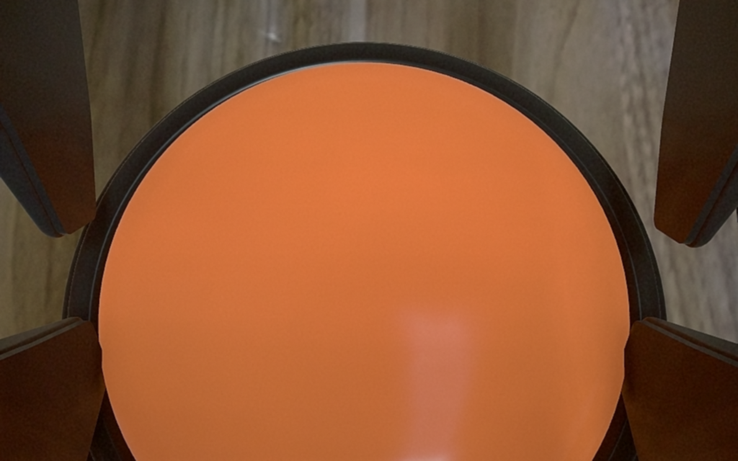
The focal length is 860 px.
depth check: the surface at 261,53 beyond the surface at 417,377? Yes.
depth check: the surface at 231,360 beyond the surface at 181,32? No.
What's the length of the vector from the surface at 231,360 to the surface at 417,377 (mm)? 24 millimeters.
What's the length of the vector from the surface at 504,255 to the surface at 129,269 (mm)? 50 millimeters.
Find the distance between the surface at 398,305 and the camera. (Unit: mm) 112 millimeters.
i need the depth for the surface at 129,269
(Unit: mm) 115 millimeters.
